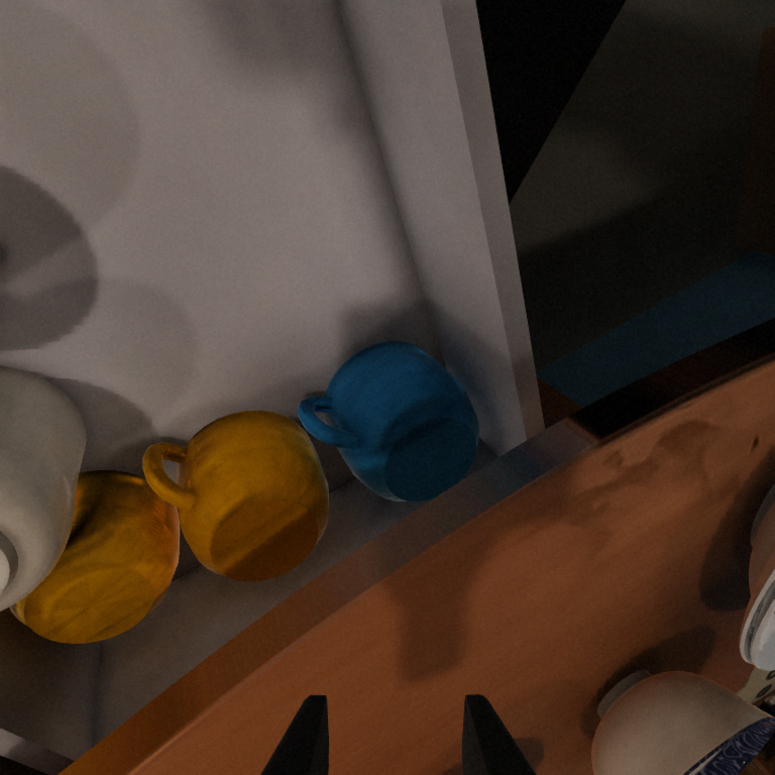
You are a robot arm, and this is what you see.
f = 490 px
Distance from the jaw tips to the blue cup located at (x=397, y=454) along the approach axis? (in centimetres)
around 18.1 centimetres
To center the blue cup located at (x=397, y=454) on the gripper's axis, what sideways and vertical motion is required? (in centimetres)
right: 0.4 centimetres / down: 3.7 centimetres
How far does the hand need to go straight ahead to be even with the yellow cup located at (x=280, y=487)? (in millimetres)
around 170 millimetres
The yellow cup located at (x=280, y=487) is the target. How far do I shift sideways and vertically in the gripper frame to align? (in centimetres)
left: 5.8 centimetres / down: 5.1 centimetres
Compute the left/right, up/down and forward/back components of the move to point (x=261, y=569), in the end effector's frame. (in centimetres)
left: 7.2 centimetres / down: 10.2 centimetres / forward: 17.0 centimetres
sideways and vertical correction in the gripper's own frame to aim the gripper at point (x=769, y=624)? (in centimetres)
right: 20.3 centimetres / down: 12.1 centimetres
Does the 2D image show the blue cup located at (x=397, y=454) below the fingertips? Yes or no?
no
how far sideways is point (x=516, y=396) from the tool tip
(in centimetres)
right: 6.5 centimetres
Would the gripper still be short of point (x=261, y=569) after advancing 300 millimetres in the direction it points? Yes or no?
no
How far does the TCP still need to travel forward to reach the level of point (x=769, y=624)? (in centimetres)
around 15.0 centimetres
